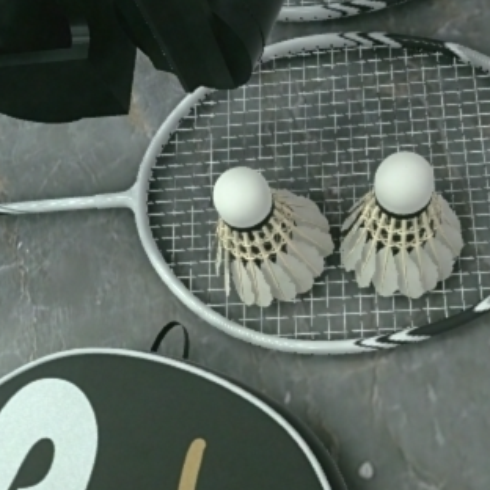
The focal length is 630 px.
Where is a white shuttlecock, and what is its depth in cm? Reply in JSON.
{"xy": [244, 184], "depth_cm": 27.5}
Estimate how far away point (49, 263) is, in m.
0.379
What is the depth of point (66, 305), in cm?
37.0
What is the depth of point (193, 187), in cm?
37.0
